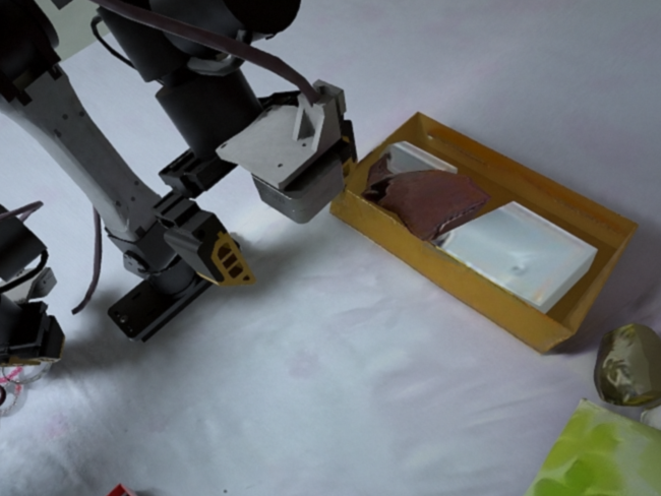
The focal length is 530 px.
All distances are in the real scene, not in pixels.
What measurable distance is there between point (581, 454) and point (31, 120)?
2.010ft

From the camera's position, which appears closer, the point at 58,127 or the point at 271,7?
the point at 271,7

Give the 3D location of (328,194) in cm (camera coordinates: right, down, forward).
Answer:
(-0.1, -3.2, 31.6)

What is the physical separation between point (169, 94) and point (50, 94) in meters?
0.245

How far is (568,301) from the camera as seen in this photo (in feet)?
2.234

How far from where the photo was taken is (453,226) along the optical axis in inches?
28.71

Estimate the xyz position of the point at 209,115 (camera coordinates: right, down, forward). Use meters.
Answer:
(-0.075, -0.083, 0.334)

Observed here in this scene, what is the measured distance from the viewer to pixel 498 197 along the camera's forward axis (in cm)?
79.4

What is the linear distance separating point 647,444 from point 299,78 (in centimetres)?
46.3

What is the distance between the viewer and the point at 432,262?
707 mm

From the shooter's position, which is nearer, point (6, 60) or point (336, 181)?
point (336, 181)

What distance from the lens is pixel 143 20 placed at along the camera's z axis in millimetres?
220

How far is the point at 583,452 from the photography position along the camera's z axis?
0.515m

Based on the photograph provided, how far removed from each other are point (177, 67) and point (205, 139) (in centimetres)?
4.7

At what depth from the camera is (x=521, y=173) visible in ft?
2.513

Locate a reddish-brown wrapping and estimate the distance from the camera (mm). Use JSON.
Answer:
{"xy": [434, 190], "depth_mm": 729}

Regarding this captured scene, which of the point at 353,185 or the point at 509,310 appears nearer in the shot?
the point at 509,310

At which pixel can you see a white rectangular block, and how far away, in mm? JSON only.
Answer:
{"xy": [505, 241], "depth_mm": 687}

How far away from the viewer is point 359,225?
0.780m
